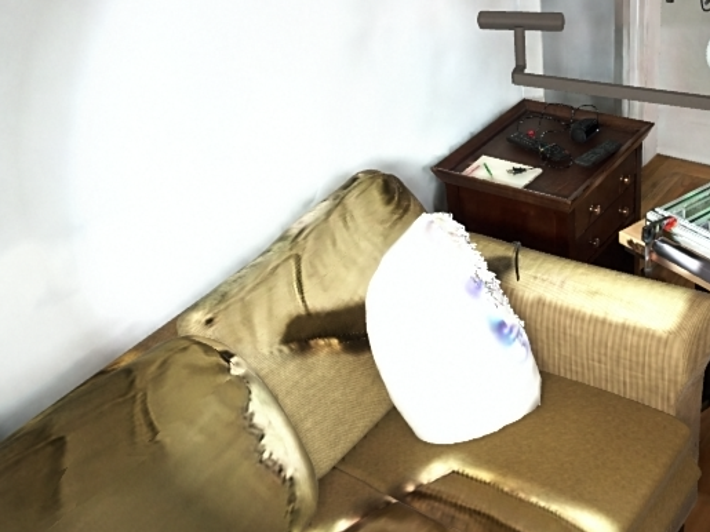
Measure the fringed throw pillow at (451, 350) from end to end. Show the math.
Actual size ≈ 44.4 cm
Edges: (397, 240), (492, 431)
Size in the image = √((492 − 397)² + (431 − 240)²) = 213 px
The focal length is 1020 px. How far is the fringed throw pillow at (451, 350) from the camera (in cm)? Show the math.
Depth = focal length × actual size ÷ size in the image = 1020 × 44.4 ÷ 213 = 212.6 cm
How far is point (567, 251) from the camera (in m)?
2.65
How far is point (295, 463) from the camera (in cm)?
190.5
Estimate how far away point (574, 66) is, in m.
4.22
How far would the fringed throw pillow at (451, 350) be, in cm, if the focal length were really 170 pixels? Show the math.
Depth = focal length × actual size ÷ size in the image = 170 × 44.4 ÷ 213 = 35.4 cm
